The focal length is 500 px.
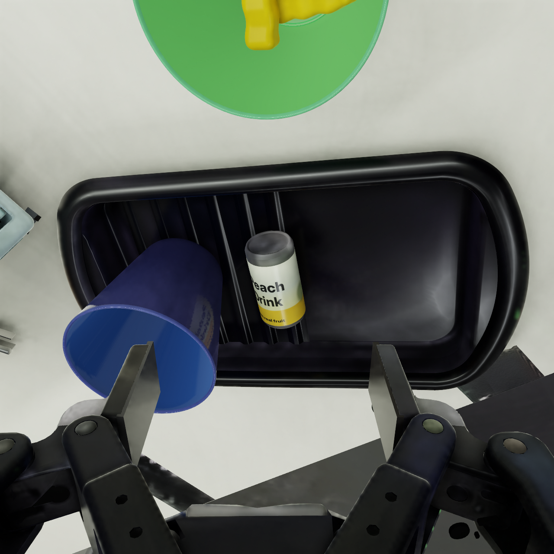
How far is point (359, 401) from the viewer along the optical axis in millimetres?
366

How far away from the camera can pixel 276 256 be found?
266mm

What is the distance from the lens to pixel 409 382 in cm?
30.2

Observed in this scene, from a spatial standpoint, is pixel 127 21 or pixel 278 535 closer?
pixel 278 535

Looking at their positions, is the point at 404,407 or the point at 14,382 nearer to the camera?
the point at 404,407

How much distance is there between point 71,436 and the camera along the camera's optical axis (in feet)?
0.405

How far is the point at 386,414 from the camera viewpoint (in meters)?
0.147

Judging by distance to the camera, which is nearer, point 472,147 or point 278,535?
point 278,535

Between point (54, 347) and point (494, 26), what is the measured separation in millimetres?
355

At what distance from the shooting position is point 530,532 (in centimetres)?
12.1

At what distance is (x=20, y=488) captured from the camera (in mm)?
120

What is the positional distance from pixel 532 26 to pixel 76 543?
674 millimetres

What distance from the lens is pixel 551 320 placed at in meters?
0.296

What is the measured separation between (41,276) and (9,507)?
24.9 cm

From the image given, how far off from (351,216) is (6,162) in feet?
0.663

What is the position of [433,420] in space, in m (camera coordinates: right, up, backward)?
(0.040, -0.037, -0.129)

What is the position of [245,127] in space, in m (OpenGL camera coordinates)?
(-0.016, 0.076, -0.256)

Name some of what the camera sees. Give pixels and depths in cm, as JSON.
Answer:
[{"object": "yellow toy", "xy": [258, 29], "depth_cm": 19.1}, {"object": "small can", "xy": [273, 245], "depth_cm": 27.4}]
